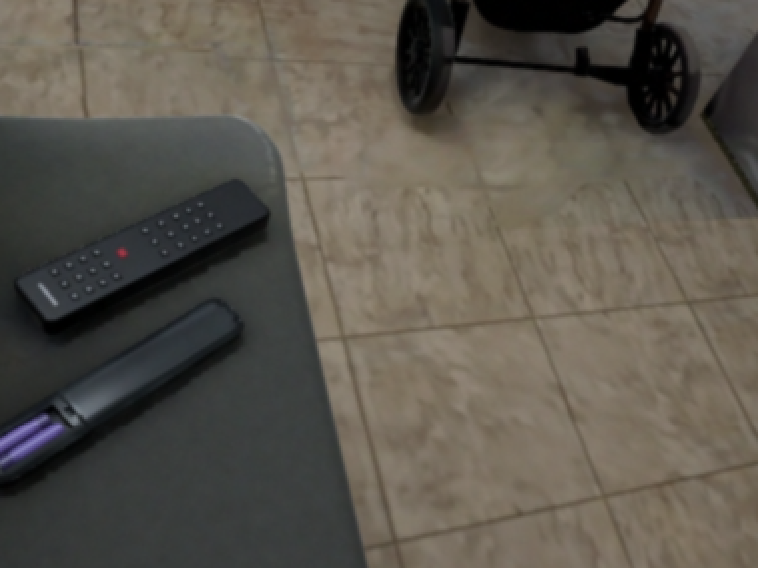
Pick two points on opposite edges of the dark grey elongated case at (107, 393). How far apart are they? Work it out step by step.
Actual size ≈ 4.0 cm
Opposite edges: (91, 369), (122, 416)
Size in the image = √((122 − 91)² + (416 − 369)²) = 56 px
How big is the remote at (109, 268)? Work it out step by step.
Actual size ≈ 20.1 cm
Opposite edges: (27, 310), (256, 195)
Size in the image = √((256 − 27)² + (310 − 195)²) = 256 px
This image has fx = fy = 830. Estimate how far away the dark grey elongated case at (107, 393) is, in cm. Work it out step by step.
Depth = focal length × actual size ÷ size in the image = 830 × 4.0 ÷ 56 = 59.3 cm
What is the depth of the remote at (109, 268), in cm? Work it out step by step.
Depth = focal length × actual size ÷ size in the image = 830 × 20.1 ÷ 256 = 65.2 cm
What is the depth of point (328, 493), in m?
0.609
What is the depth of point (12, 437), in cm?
54.5
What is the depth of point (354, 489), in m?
1.226
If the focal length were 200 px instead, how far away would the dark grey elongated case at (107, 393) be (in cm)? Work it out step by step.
Depth = focal length × actual size ÷ size in the image = 200 × 4.0 ÷ 56 = 14.3 cm
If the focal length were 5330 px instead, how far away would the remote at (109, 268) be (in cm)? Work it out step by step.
Depth = focal length × actual size ÷ size in the image = 5330 × 20.1 ÷ 256 = 418.5 cm
